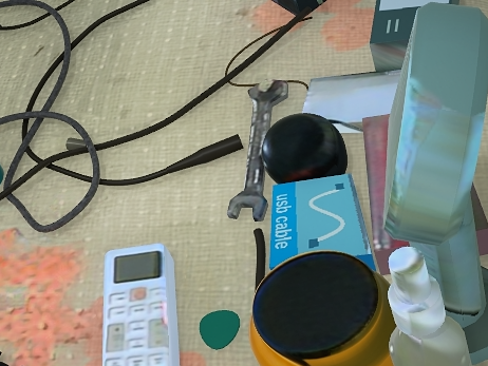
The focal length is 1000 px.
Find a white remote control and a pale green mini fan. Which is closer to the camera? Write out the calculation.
White remote control: at (147, 277), depth ≈ 62.1 cm
Pale green mini fan: at (414, 201), depth ≈ 40.6 cm
Compare the depths: 40.6 < 62.1
Closer: pale green mini fan
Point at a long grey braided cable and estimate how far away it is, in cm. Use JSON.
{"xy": [26, 214], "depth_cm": 70.3}
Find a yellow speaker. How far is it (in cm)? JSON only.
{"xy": [337, 324], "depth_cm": 51.1}
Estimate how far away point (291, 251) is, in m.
0.599
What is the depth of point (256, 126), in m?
0.691
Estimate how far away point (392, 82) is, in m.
0.672
